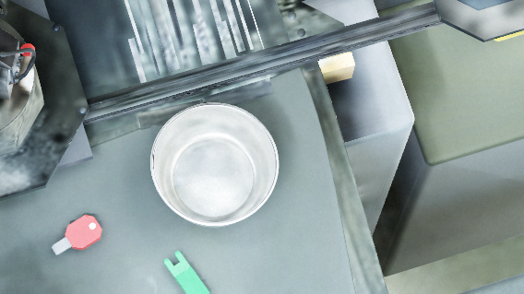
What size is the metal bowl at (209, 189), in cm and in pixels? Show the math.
True span ≈ 11.9 cm
Edge pixels: (169, 119), (259, 208)
Span in pixels = √((259 − 169)² + (208 − 119)²) = 127 px
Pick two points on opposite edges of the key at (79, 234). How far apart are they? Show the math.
True span ≈ 4.9 cm
Edge pixels: (53, 251), (98, 223)
Span in pixels = √((98 − 53)² + (251 − 223)²) = 53 px
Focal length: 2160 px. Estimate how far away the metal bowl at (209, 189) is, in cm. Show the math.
Distance = focal length × true span / span in pixels = 2160 × 11.9 / 127 = 202.4 cm
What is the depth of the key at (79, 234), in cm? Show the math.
Distance = focal length × true span / span in pixels = 2160 × 4.9 / 53 = 199.7 cm
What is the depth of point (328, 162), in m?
2.058
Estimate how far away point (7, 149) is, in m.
2.001
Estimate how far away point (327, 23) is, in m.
2.098
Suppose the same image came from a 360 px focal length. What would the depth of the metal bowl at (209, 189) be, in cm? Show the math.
Distance = focal length × true span / span in pixels = 360 × 11.9 / 127 = 33.7 cm
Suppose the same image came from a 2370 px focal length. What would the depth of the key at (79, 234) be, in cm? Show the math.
Distance = focal length × true span / span in pixels = 2370 × 4.9 / 53 = 219.1 cm
